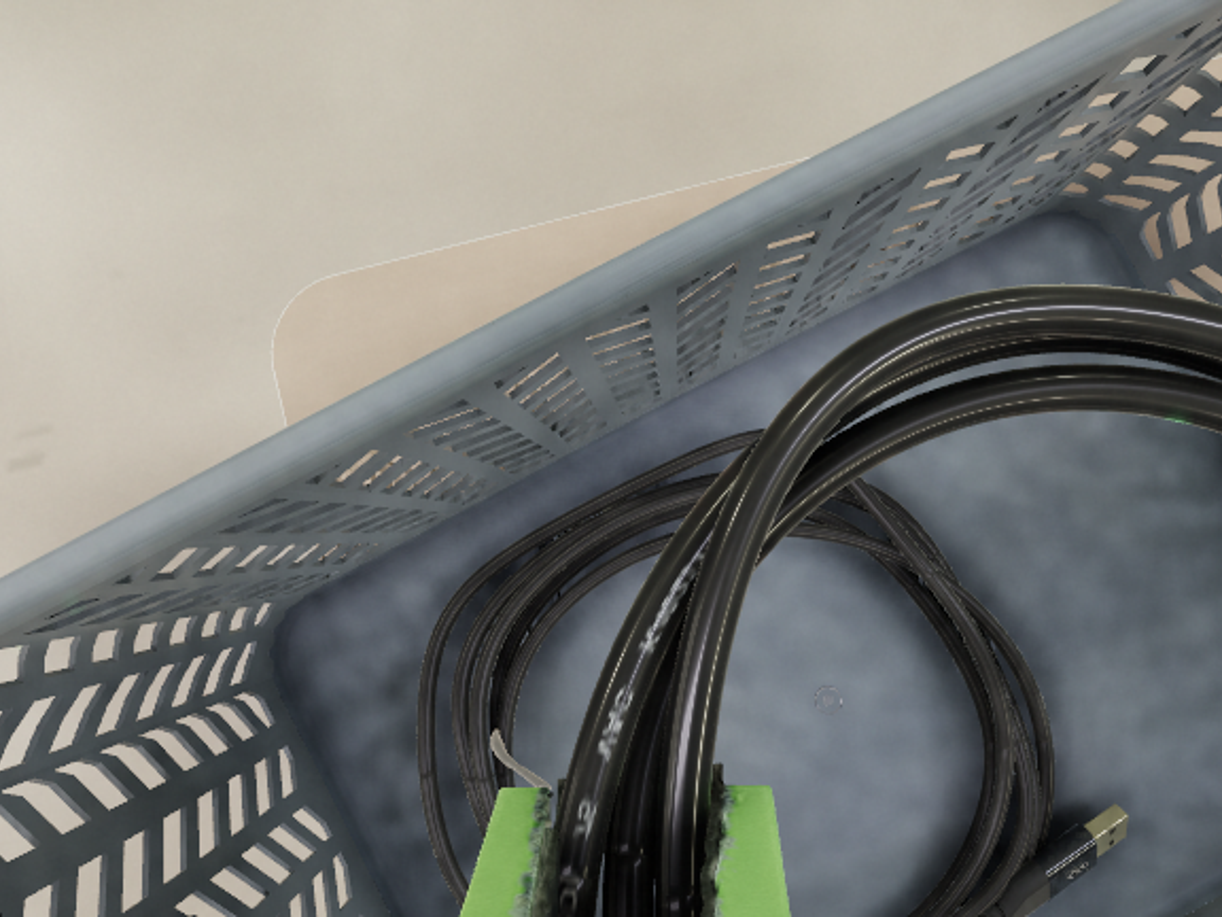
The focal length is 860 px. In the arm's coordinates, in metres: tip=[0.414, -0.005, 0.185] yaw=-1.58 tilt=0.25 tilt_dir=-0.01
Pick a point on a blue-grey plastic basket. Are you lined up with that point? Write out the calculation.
Blue-grey plastic basket: pixel (527, 468)
Where the gripper would land: (650, 653)
Offset right in the image ~ -0.036 m
Offset up in the image ~ 0.055 m
Image right, in the arm's axes = (cos(yaw), sin(yaw)) = (cos(-1.58), sin(-1.58)) = (-0.009, -1.000)
Image up, in the arm's axes = (-sin(yaw), cos(yaw)) = (1.000, -0.009)
Move = offset right * image right + offset up * image up = -0.036 * (-0.009, -1.000) + 0.055 * (1.000, -0.009) = (0.055, 0.036) m
Target = tip + move = (0.414, -0.005) + (0.055, 0.036) = (0.469, 0.031) m
Distance to move = sqrt(0.055**2 + 0.036**2) = 0.066 m
Lined up (within 0.02 m)? 0.066 >= 0.02, so no
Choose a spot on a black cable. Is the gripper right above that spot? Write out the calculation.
Black cable: pixel (1019, 892)
Where the gripper would land: (650, 653)
Offset right in the image ~ 0.100 m
Offset up in the image ~ -0.061 m
Image right, in the arm's axes = (cos(yaw), sin(yaw)) = (cos(-1.58), sin(-1.58)) = (-0.009, -1.000)
Image up, in the arm's axes = (-sin(yaw), cos(yaw)) = (1.000, -0.009)
Move = offset right * image right + offset up * image up = 0.100 * (-0.009, -1.000) + (-0.061) * (1.000, -0.009) = (-0.062, -0.099) m
Target = tip + move = (0.414, -0.005) + (-0.062, -0.099) = (0.352, -0.104) m
Distance to move = sqrt((-0.062)**2 + (-0.099)**2) = 0.117 m
Lined up (within 0.02 m)? 0.117 >= 0.02, so no
